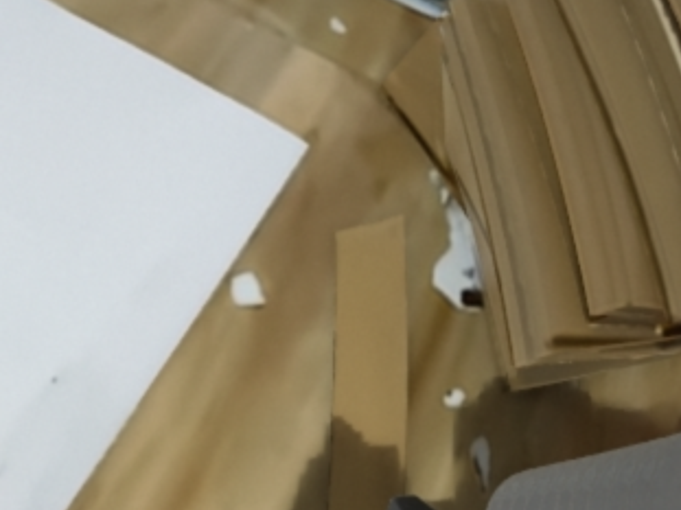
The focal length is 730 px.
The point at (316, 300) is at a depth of 41 centimetres.
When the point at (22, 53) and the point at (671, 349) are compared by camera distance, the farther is the point at (22, 53).
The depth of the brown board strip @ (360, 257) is 42 centimetres.
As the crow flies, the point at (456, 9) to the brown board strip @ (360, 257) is 15 centimetres.
